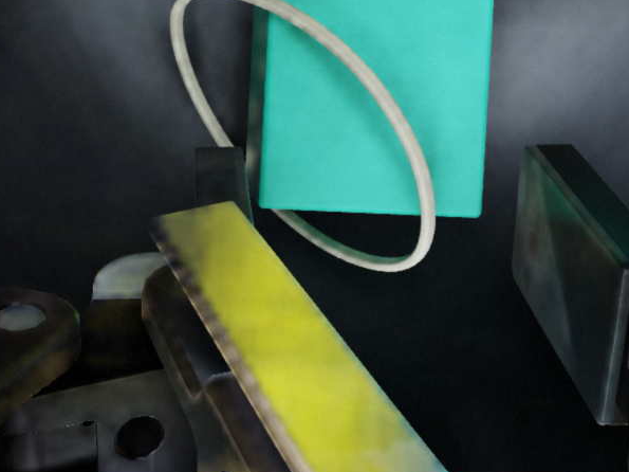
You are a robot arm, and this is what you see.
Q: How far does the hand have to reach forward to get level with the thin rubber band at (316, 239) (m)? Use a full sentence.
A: Ignoring sideways offset, the thin rubber band at (316, 239) is ahead of the fingertips along the approach axis by 0.011 m.
